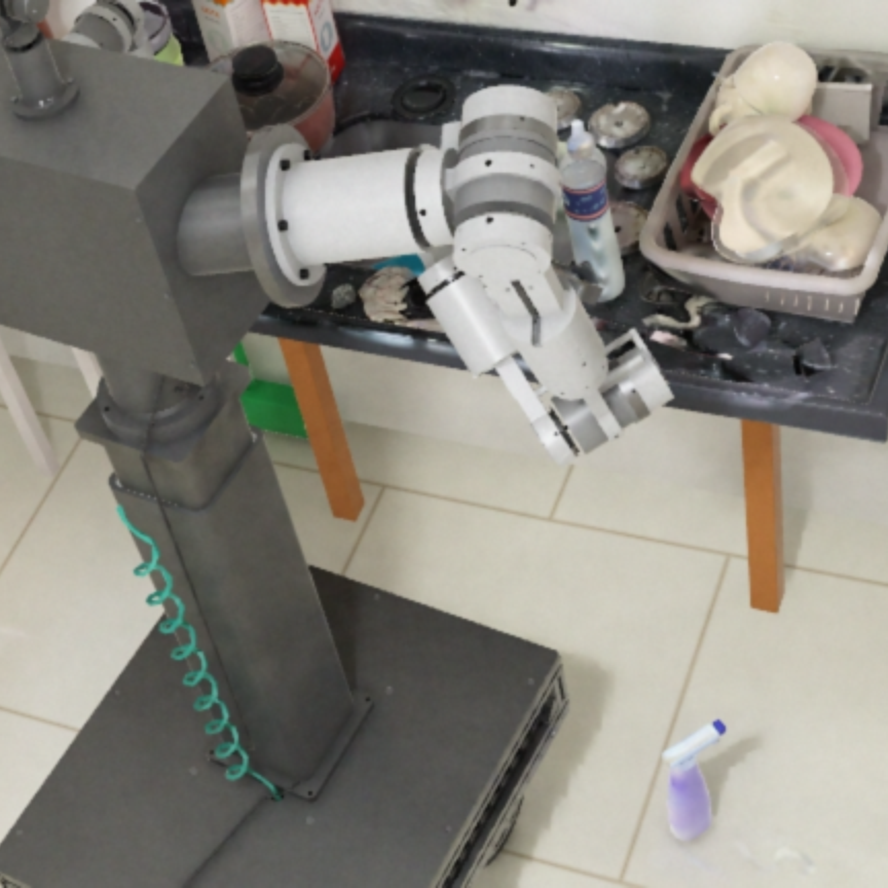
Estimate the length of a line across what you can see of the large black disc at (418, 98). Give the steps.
True size ≈ 9.5 cm
Edges: (390, 105), (456, 89)
Size in the image = √((456 − 390)² + (105 − 89)²) = 68 px
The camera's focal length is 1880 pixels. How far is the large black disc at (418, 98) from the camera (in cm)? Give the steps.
Distance from the camera = focal length × true size / size in the image = 1880 × 9.5 / 68 = 262.6 cm
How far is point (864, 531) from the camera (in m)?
3.092
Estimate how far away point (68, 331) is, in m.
1.891
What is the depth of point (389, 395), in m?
3.378
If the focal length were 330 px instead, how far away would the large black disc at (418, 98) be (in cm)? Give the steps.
Distance from the camera = focal length × true size / size in the image = 330 × 9.5 / 68 = 46.1 cm
